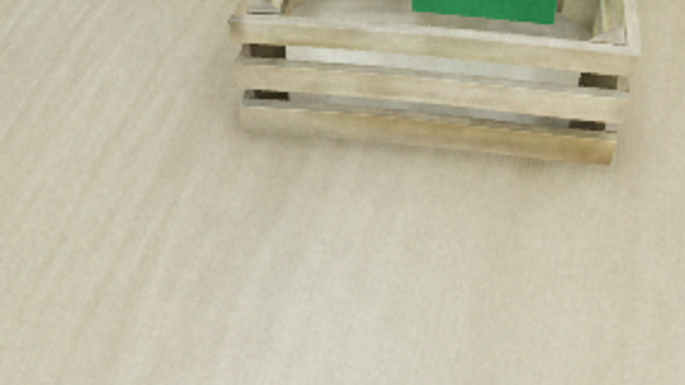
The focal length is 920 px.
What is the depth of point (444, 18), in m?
0.435
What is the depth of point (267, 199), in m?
0.366
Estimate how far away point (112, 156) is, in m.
0.385
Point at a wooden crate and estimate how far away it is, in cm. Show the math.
Position in the image: (327, 83)
Opposite edges: (237, 4), (641, 41)
Size in the image = √((641 - 237)² + (41 - 4)²) = 406 px
Actual size ≈ 15.8 cm
Distance from the camera = focal length × actual size / size in the image = 920 × 15.8 / 406 = 35.8 cm
